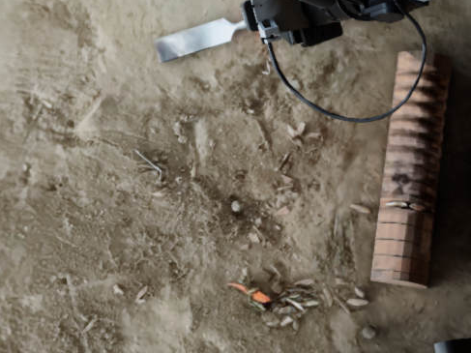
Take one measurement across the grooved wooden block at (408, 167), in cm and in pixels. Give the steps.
True size ≈ 7.2 cm
Endpoints: (385, 164), (440, 171)
Apparent size = √((440 - 385)² + (171 - 164)²) = 55 px
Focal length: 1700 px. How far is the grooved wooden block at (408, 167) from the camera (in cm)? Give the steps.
Distance from the camera = focal length × true size / apparent size = 1700 × 7.2 / 55 = 222.5 cm
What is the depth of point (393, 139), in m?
2.257
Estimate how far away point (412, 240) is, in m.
2.193
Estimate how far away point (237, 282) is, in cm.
223.0
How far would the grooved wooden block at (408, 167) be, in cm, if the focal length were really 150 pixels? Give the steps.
Distance from the camera = focal length × true size / apparent size = 150 × 7.2 / 55 = 19.6 cm
